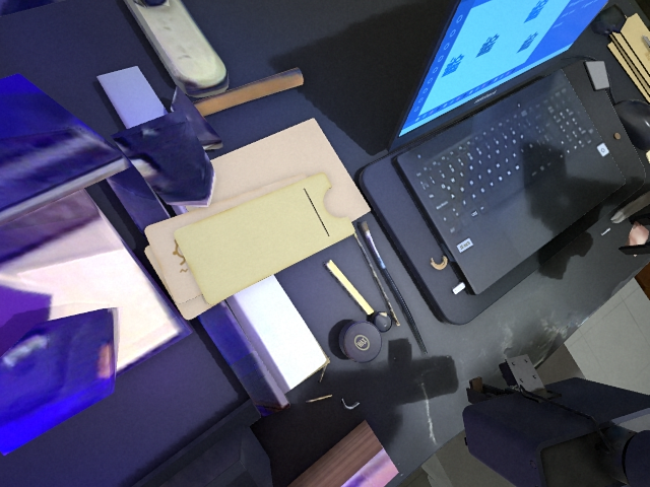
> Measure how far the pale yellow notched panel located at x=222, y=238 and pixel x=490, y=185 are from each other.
39.7 centimeters
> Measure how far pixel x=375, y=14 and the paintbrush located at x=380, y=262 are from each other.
40.9 centimeters
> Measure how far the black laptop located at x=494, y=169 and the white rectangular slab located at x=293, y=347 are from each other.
39.8 centimeters
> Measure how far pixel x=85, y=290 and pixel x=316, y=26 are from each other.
48.5 centimeters
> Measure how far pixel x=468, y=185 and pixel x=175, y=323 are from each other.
44.1 centimeters
